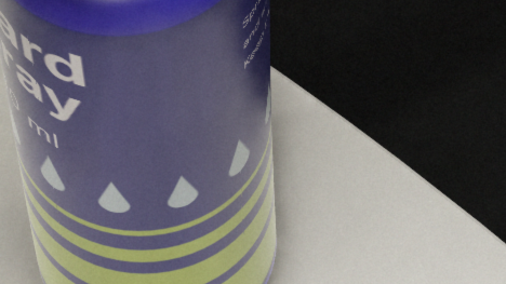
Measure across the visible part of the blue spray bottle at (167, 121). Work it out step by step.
True size ≈ 4.9 cm
Endpoints: (11, 125), (271, 119)
Size in the image = sqrt((271 - 11)^2 + (125 - 119)^2) = 260 px
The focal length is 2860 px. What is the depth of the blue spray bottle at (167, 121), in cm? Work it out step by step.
Depth = focal length * true size / size in the image = 2860 * 4.9 / 260 = 53.9 cm
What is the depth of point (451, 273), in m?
0.613
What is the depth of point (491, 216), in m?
1.431
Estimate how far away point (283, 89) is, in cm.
63.4
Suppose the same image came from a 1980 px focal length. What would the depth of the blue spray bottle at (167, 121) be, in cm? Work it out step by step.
Depth = focal length * true size / size in the image = 1980 * 4.9 / 260 = 37.3 cm
